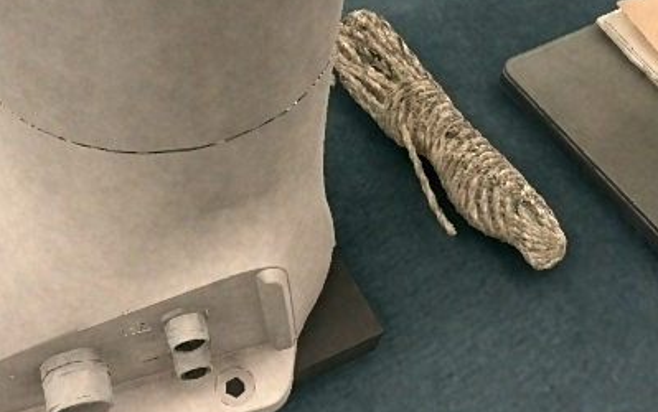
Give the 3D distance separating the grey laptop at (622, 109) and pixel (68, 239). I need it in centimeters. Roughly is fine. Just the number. 33
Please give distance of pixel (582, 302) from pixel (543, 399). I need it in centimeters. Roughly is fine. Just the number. 6
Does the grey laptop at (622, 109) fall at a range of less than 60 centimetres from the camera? Yes
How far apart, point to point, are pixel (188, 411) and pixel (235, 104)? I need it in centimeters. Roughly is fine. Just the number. 15
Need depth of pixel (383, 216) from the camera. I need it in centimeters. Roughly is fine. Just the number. 35
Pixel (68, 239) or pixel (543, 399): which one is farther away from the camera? pixel (543, 399)
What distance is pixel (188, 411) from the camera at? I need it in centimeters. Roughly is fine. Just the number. 26
